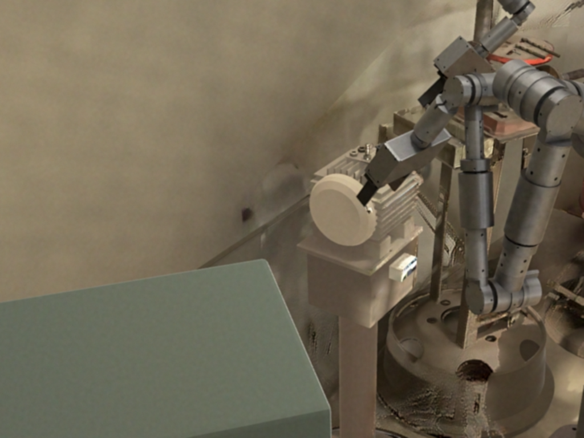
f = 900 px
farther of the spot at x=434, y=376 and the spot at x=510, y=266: spot at x=434, y=376
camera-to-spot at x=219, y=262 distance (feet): 8.2
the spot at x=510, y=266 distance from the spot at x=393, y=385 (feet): 5.1
